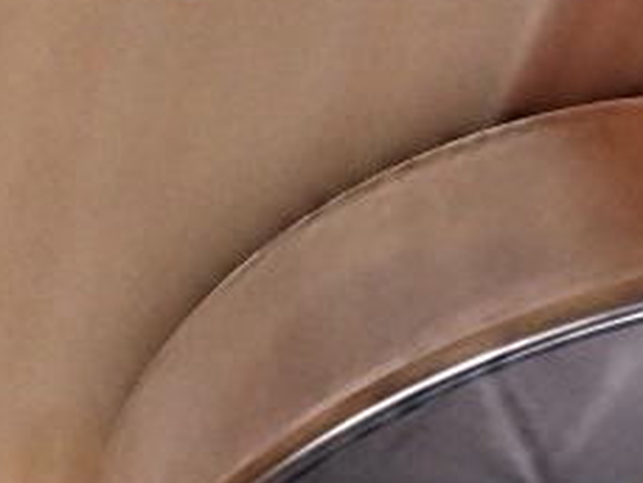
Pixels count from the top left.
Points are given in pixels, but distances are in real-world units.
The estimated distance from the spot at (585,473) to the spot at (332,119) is five centimetres.
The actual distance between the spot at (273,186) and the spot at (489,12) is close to two centimetres.
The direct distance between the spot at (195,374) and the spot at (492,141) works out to three centimetres.
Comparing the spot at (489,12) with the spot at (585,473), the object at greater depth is the spot at (585,473).
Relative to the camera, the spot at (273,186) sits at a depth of eleven centimetres.
